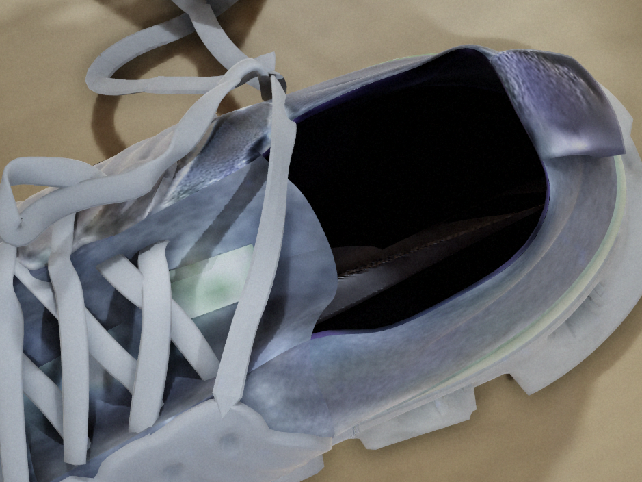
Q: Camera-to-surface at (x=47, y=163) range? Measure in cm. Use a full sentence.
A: The z-distance from the camera to the surface at (x=47, y=163) is 29.6 centimetres.
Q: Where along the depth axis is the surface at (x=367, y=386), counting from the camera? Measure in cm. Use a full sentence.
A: By my estimate, the surface at (x=367, y=386) is 32.9 centimetres from the camera.
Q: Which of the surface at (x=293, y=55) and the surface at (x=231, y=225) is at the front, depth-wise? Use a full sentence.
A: Of the surface at (x=293, y=55) and the surface at (x=231, y=225), the lower depth value goes to the surface at (x=231, y=225).
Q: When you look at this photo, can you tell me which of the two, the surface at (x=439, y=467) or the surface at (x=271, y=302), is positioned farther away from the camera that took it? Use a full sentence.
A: Of the surface at (x=439, y=467) and the surface at (x=271, y=302), the camera is farther from the surface at (x=439, y=467).
